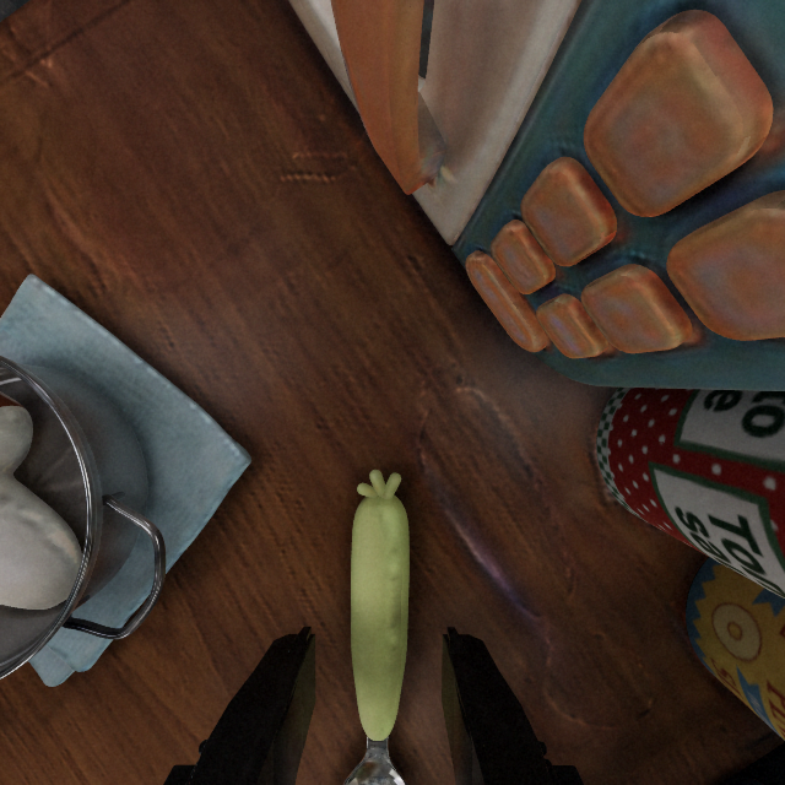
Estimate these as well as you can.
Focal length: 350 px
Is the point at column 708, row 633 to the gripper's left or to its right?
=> Right, I think.
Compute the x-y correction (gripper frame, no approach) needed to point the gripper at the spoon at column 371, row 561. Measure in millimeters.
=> You'd move 3 millimeters to the left and 32 millimeters up.
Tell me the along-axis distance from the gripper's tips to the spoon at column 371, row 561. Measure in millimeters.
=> 6 millimeters in the pointing direction.
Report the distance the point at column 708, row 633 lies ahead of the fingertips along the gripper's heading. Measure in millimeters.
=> About 12 millimeters, forward only.
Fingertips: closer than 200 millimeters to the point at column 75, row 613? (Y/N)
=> Y.
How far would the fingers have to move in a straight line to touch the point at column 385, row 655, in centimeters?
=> About 0.7 centimeters straight-line.
